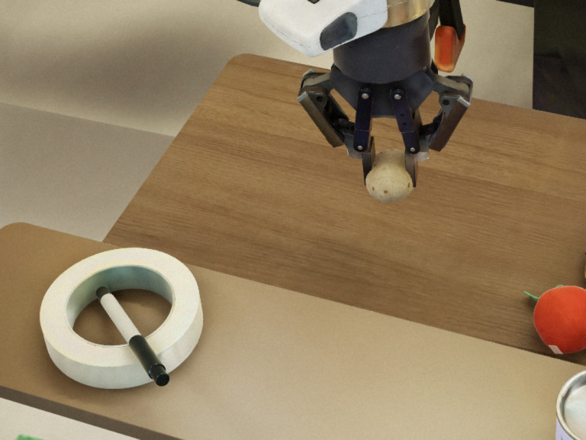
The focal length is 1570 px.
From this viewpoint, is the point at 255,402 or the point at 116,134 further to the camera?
the point at 116,134

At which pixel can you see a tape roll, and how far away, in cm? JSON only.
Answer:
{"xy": [162, 281], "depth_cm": 112.4}

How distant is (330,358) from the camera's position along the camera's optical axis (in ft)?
3.56

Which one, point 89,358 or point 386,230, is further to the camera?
point 386,230

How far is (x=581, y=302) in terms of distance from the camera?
3.972 feet

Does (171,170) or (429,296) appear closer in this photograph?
(429,296)

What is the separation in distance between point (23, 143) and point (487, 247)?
141.8 centimetres

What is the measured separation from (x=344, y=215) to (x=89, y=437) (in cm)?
87.8

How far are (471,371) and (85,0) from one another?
195.2 centimetres

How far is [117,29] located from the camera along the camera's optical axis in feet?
9.21

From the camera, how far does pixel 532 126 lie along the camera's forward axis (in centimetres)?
143.9

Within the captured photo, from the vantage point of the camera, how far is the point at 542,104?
5.540ft

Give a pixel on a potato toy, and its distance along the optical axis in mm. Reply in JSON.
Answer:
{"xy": [382, 179], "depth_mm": 1261}

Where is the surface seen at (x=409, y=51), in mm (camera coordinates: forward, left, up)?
(1166, -87, 125)

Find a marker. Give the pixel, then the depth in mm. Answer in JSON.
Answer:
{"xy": [122, 326], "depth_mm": 1080}

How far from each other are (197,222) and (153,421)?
1.148 ft

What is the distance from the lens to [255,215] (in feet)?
4.54

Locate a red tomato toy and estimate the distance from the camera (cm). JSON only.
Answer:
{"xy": [569, 312], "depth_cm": 120.6}

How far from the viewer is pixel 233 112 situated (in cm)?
148.9

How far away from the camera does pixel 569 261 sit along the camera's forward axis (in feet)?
4.30

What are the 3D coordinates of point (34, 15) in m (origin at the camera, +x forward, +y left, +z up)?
(2.863, 0.471, 0.372)
